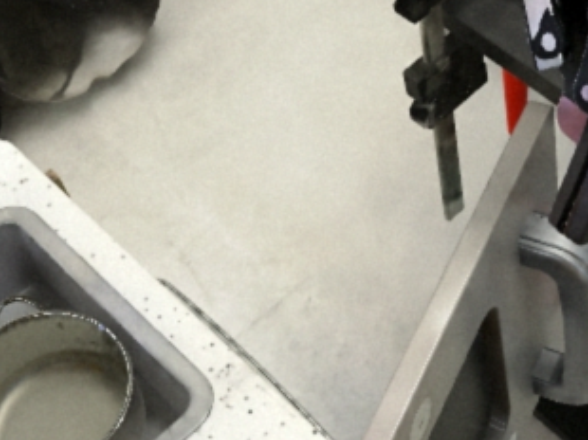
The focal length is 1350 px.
(1) By how much does the camera's distance to the black bag at (38, 33) exceed its distance to the silver pot at (71, 427)? Tell me briefly.
Solution: By about 73 cm.
(2) By how much does the camera's distance to the surface at (262, 137) exceed its distance to the surface at (165, 323)? Tell me briefly.
Solution: By about 83 cm.
(3) By how much does the camera's distance to the surface at (82, 46) exceed its distance to the surface at (528, 266)? Tell me briefly.
Solution: By about 129 cm.
